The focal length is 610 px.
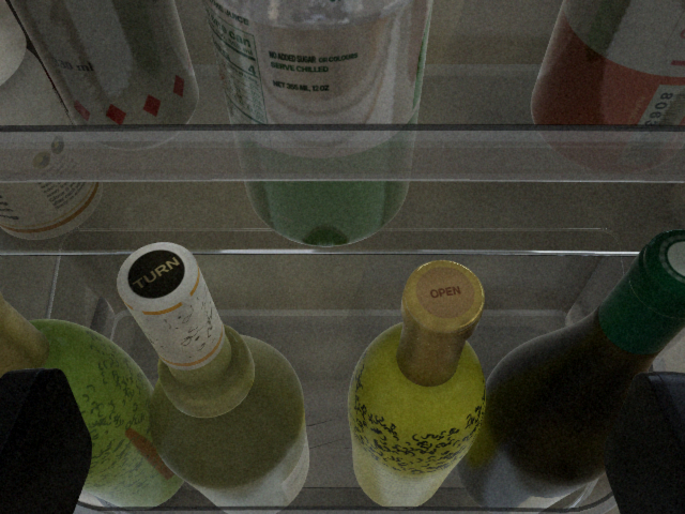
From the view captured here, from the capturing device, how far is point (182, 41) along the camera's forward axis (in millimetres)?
246

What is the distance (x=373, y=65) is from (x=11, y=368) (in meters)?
0.199

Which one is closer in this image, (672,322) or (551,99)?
(672,322)

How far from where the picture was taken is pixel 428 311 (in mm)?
215

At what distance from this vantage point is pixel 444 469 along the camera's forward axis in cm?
31.3

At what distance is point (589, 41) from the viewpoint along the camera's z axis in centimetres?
21.2

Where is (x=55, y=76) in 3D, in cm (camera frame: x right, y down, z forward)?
(-11.0, -6.9, 23.3)

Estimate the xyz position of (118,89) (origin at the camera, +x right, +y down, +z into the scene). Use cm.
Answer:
(-8.5, -6.4, 23.2)

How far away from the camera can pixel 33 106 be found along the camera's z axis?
199 mm

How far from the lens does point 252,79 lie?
0.168 meters

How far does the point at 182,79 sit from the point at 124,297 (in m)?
0.097

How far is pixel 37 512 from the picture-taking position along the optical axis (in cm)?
7.9

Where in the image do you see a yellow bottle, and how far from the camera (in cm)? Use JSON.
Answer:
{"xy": [405, 380], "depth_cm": 26.6}

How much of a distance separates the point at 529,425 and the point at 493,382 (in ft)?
0.118

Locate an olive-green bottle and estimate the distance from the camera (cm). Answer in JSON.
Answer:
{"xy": [210, 418], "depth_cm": 28.7}

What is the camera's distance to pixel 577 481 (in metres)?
0.311

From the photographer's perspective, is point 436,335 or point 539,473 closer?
point 436,335

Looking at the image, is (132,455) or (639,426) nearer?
(639,426)

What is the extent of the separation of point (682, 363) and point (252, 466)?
3.632 feet
